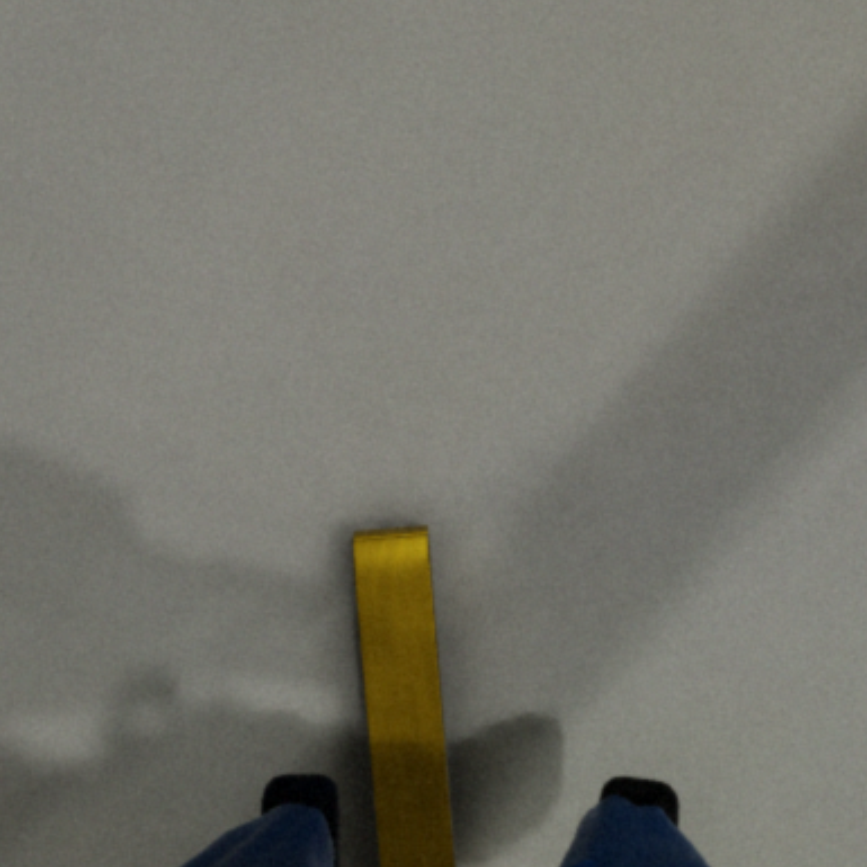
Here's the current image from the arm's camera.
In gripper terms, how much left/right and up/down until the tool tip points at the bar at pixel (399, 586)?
Left: 0.4 inches, up: 0.9 inches.
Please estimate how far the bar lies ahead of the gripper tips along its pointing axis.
1.5 inches.
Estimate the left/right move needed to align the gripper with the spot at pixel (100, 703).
Left: 2.5 inches.
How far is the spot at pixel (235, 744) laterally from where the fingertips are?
Left: 1.6 inches.
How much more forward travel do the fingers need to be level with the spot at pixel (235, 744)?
1.8 inches.
